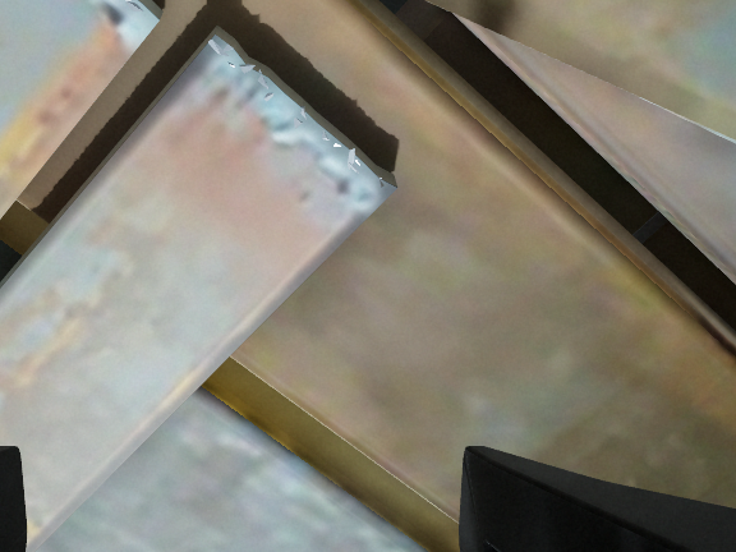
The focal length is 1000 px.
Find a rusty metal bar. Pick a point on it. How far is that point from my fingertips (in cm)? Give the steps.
Where the fingertips would meet: at (242, 492), depth: about 13.1 cm
Rusty metal bar: at (251, 199), depth: about 18.1 cm
Forward = object depth - fingertip depth = 18.1 - 13.1 = 5.0 cm
Right of the fingertips: about -0.1 cm
Down from the fingertips: about -4.2 cm
Distance = sqrt(forward^2 + right^2 + down^2) = sqrt(5.0^2 + (-0.1)^2 + (-4.2)^2) = 6.5 cm
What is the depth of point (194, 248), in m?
0.185
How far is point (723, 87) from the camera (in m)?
0.157
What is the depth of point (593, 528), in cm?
8.0
